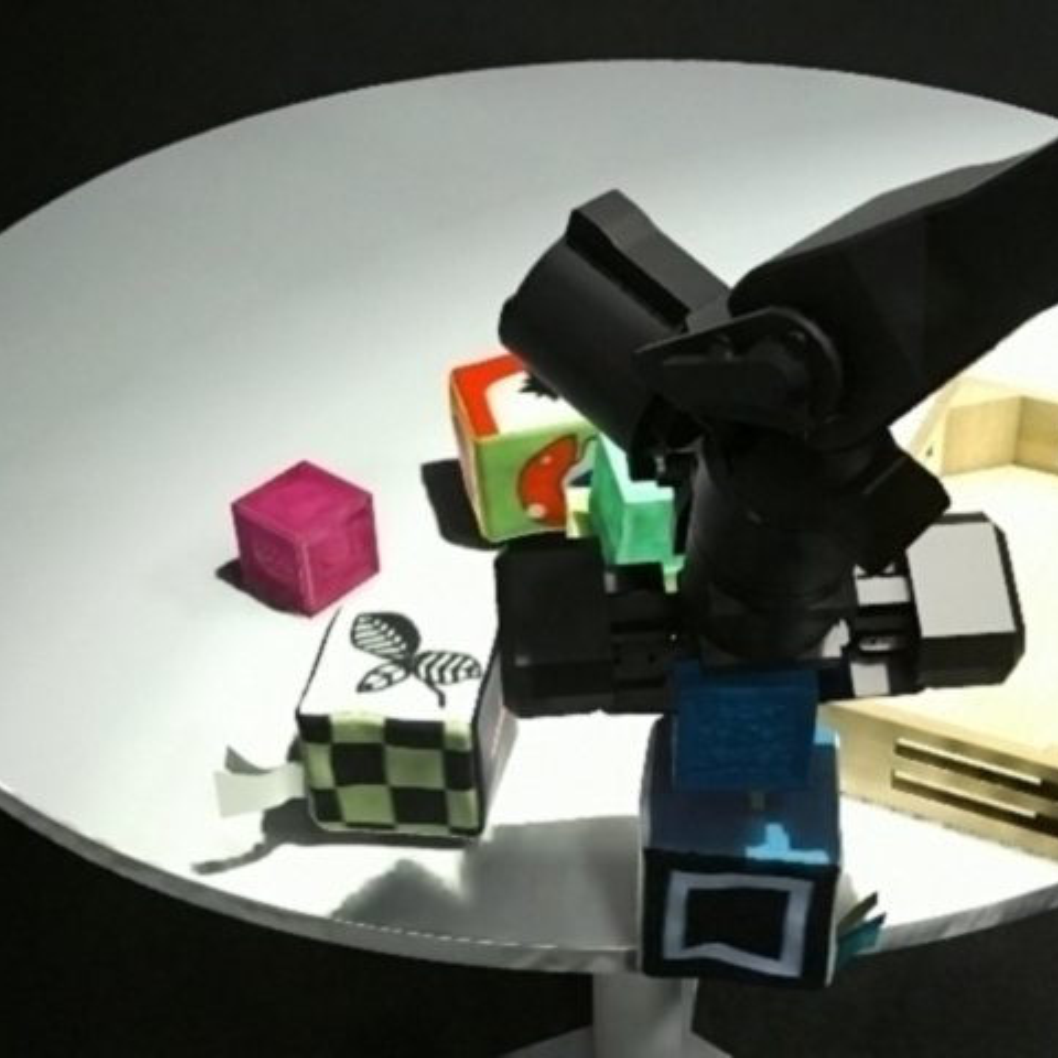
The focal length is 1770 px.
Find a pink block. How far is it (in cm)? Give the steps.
Pixel: (329, 530)
Endpoints: (272, 478), (343, 597)
Span in pixels = sqrt((343 - 272)^2 + (597 - 478)^2) = 139 px
True span ≈ 7.4 cm
Depth = focal length * true span / span in pixels = 1770 * 7.4 / 139 = 94.2 cm
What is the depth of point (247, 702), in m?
0.888
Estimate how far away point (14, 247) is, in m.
1.291
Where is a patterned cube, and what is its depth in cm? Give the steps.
Pixel: (717, 898)
Endpoints: (639, 848), (844, 860)
Span in pixels = sqrt((844 - 639)^2 + (860 - 848)^2) = 205 px
True span ≈ 8.0 cm
Depth = focal length * true span / span in pixels = 1770 * 8.0 / 205 = 69.1 cm
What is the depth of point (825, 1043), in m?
1.616
